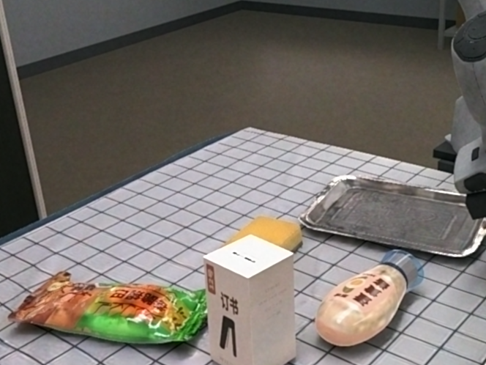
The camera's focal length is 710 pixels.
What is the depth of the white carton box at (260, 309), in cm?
73.4
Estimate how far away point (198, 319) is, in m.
0.81
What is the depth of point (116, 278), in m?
0.92
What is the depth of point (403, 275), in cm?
83.0
